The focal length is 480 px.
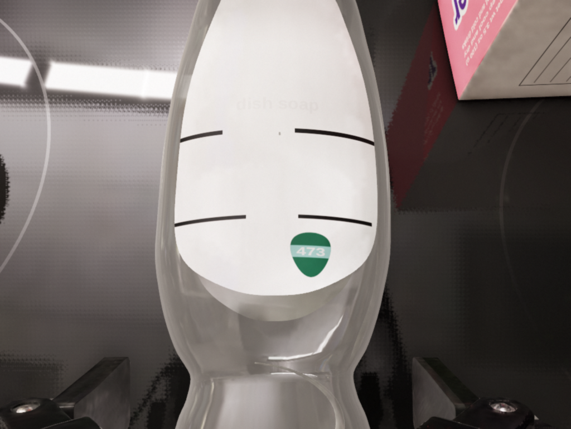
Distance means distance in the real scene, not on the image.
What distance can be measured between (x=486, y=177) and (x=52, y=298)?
20.1 cm

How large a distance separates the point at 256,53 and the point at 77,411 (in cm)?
13.2

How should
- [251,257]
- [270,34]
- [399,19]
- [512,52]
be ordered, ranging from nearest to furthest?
[251,257]
[270,34]
[512,52]
[399,19]

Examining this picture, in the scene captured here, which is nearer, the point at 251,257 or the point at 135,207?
the point at 251,257

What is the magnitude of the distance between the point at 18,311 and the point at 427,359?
167mm

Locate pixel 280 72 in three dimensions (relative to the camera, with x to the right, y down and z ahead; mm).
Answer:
(-2, -53, 179)

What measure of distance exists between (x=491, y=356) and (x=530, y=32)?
0.13 meters

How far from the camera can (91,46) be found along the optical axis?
0.25m

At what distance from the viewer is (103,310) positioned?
0.670 feet

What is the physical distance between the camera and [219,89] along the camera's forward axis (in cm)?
17.9

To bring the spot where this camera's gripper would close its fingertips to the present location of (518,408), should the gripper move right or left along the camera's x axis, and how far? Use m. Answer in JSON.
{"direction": "right", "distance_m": 0.053}

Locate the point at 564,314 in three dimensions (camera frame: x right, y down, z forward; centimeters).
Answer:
(11.7, 4.2, 20.2)

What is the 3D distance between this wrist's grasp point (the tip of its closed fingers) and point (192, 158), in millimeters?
80

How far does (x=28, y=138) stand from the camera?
23.3cm

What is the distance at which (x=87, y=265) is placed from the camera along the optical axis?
0.21m

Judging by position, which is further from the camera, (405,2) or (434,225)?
(405,2)

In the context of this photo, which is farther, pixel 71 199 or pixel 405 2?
pixel 405 2

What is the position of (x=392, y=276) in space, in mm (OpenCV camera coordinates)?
(46, 27, 208)

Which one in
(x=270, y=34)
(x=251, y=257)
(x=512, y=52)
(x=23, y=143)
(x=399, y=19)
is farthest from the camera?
(x=399, y=19)

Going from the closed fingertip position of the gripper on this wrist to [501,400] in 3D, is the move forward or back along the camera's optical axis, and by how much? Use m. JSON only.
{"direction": "back", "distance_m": 0.055}

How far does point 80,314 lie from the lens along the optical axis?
204 mm

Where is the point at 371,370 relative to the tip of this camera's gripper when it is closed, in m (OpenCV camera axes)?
(0.039, 0.010, 0.035)

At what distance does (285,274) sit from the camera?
0.15 meters

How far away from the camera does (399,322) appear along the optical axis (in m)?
0.20

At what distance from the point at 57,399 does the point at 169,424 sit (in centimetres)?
8.4

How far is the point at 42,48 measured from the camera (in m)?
0.25

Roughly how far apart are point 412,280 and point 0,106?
215 millimetres
